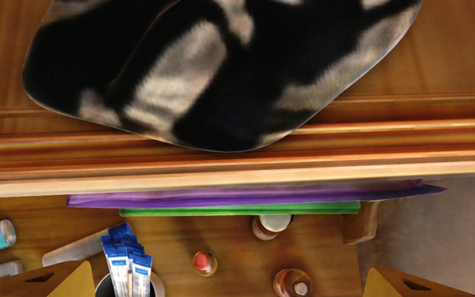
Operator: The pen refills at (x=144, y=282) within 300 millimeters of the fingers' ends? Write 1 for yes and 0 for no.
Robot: 0
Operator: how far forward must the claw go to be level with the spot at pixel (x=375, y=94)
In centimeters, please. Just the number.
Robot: 5.9
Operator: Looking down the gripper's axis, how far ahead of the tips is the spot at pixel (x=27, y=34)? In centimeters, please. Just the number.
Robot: 7.8
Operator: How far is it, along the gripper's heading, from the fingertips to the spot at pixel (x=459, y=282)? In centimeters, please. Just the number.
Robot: 22.9
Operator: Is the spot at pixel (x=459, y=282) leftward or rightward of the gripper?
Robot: right
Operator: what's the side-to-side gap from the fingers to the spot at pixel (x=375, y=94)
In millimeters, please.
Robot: right: 53
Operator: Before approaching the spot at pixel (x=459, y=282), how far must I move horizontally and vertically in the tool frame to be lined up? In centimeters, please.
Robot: right: 25.5, then down: 24.2
